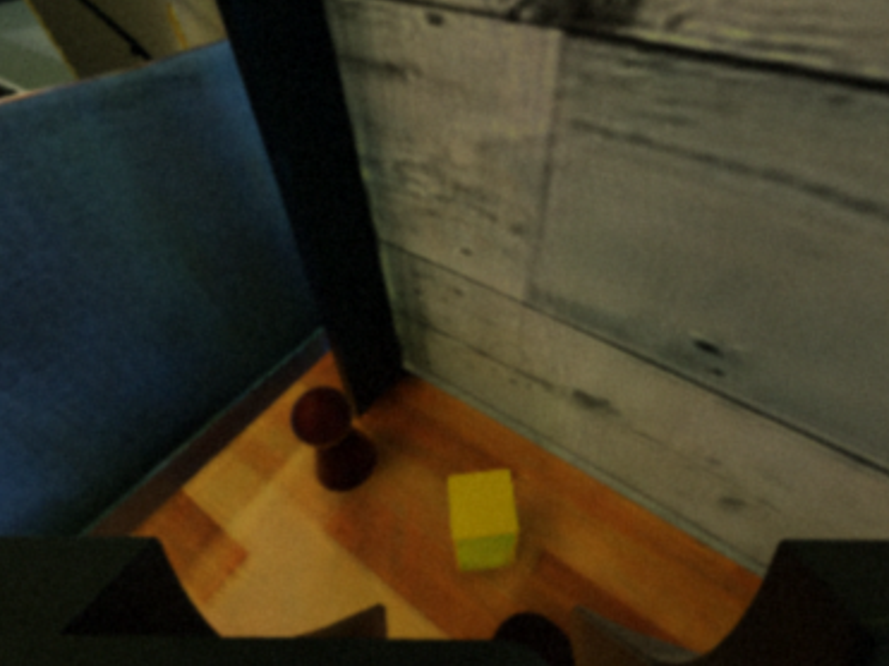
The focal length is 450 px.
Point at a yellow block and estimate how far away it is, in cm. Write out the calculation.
Position in the image: (480, 521)
Endpoints: (450, 524), (517, 516)
Size in pixels = √((517 - 450)² + (524 - 516)²) = 67 px
True size ≈ 2.9 cm
Depth = focal length × true size / size in pixels = 450 × 2.9 / 67 = 19.5 cm
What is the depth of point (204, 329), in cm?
31.9
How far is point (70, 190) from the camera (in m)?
0.236
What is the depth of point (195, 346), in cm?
31.7
